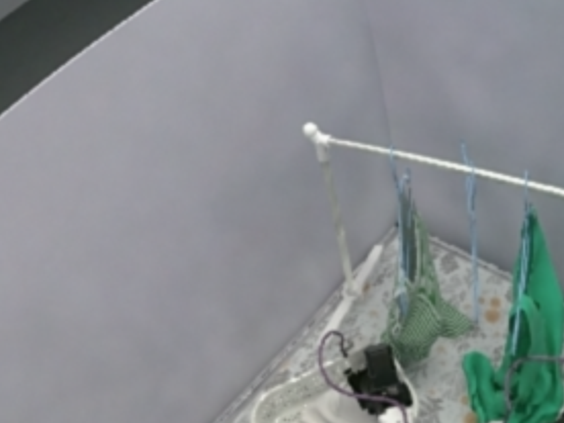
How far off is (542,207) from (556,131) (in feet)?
0.740

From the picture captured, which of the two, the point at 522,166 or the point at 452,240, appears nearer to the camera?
the point at 522,166

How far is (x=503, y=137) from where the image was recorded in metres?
1.182

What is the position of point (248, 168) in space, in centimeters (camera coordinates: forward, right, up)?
(111.1, -6.5, 8.4)

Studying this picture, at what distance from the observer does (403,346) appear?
1.123 metres

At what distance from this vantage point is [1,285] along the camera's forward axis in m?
0.788

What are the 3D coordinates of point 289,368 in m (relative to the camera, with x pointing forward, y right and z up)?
(1.389, 0.021, -0.391)

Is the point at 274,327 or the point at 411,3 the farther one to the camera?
the point at 274,327

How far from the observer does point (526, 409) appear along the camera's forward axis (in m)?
1.128

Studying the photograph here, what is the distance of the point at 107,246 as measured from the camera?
920 millimetres

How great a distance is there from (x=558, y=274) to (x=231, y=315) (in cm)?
82.0

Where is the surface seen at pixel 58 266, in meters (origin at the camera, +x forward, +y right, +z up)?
(0.859, -0.356, -0.084)

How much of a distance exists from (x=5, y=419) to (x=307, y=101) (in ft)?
2.794

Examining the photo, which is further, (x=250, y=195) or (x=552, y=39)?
(x=250, y=195)

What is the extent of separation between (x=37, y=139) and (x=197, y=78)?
297mm

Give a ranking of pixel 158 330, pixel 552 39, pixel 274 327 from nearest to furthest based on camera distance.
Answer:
pixel 552 39 < pixel 158 330 < pixel 274 327

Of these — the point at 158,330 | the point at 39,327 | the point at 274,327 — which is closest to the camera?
the point at 39,327

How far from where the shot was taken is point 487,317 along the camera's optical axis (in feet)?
4.428

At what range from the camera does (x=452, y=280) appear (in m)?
1.451

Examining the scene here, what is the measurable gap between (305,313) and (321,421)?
0.301 metres

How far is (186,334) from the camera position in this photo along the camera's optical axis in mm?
1147

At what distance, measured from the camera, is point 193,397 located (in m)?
1.240

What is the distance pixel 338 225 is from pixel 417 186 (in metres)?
0.351
